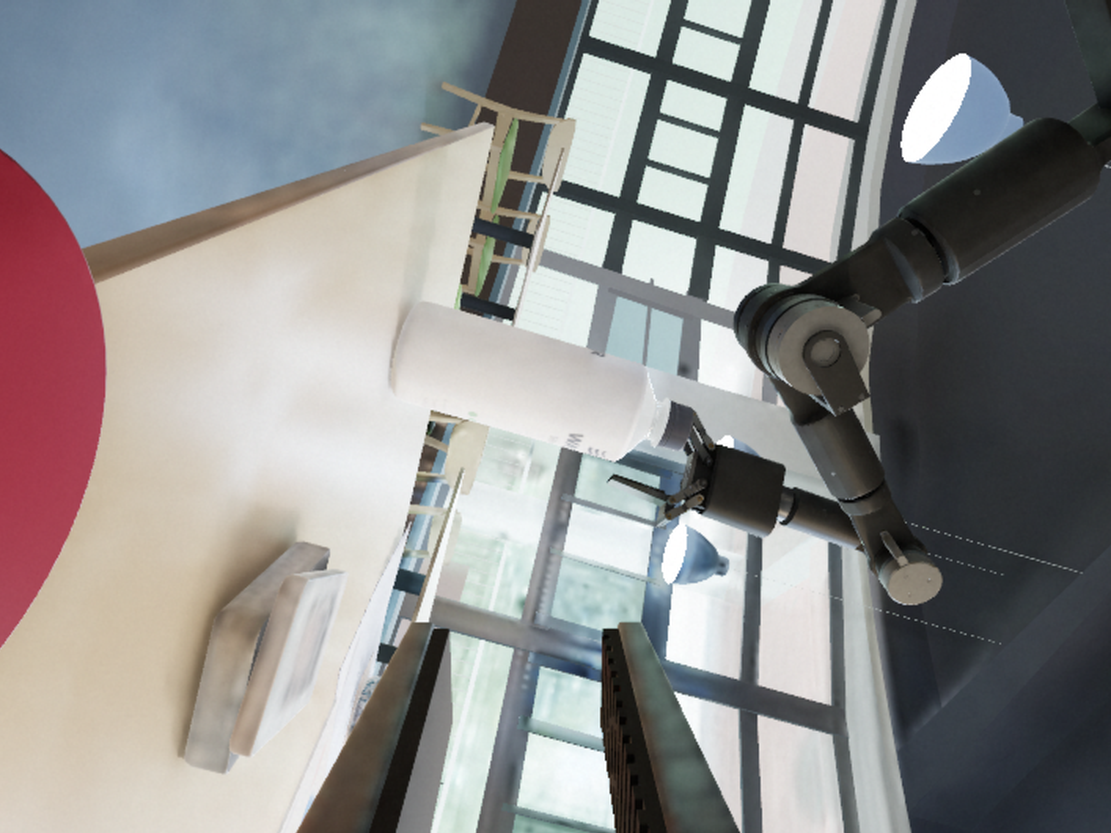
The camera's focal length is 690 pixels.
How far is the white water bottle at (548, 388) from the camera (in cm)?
43.5
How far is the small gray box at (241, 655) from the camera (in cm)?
25.9
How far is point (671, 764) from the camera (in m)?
0.089
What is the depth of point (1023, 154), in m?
0.554
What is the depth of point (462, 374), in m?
0.420
